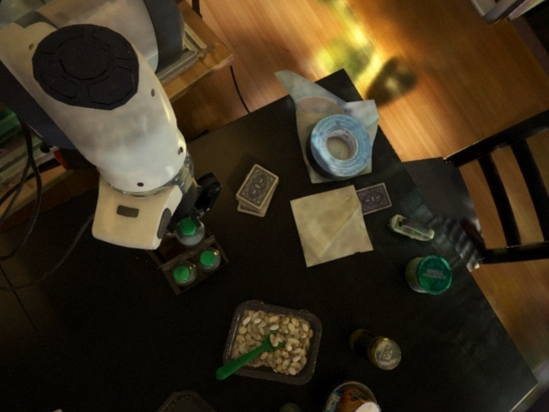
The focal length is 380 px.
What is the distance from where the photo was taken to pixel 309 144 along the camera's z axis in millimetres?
880

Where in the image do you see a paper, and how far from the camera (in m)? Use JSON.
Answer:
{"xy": [318, 100], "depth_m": 0.935}

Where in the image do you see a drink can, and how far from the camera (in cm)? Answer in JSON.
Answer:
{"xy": [375, 354], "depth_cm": 72.4}

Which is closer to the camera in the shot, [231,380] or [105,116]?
[105,116]

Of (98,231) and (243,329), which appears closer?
(98,231)

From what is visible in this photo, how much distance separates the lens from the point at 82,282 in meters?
0.80

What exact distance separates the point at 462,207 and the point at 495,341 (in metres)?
0.51

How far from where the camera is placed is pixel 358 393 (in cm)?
77.6

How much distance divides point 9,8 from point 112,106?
34.1 cm

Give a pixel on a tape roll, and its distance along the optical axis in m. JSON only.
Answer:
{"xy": [334, 122], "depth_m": 0.892}

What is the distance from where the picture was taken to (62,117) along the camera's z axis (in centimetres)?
28.4

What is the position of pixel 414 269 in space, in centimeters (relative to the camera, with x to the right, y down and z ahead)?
(33.0, 14.7, 86.9)

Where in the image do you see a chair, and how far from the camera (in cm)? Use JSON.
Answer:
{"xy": [461, 229], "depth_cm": 127.0}

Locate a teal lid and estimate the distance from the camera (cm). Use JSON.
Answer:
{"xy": [432, 279], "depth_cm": 85.0}

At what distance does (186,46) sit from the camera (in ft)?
2.71

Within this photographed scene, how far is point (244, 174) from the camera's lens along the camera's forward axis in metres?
0.89

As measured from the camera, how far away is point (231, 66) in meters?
1.74

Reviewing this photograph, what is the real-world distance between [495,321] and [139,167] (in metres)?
0.95

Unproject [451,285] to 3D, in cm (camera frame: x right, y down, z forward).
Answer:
(44.5, 19.8, 92.3)

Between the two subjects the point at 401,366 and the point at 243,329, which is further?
the point at 401,366

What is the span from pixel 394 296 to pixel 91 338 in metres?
0.66

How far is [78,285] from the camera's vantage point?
0.80m
